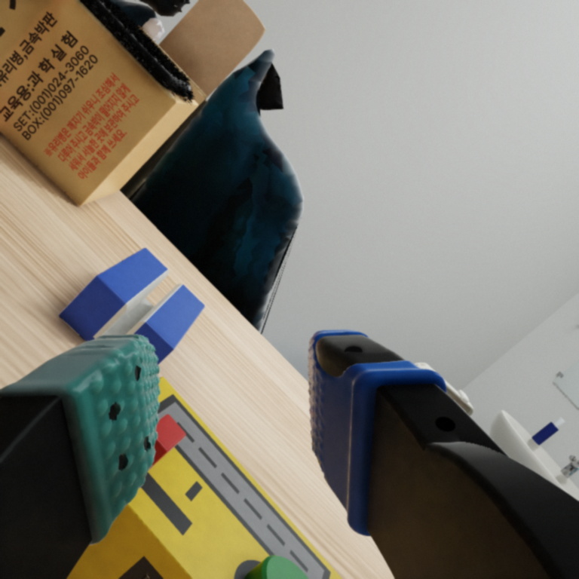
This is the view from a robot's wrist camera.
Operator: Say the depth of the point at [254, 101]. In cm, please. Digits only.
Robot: 59.5
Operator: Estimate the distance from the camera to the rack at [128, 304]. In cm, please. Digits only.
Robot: 30.6
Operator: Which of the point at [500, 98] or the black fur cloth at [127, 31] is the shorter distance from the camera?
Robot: black fur cloth at [127, 31]
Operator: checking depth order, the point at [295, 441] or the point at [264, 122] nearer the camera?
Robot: point at [295, 441]
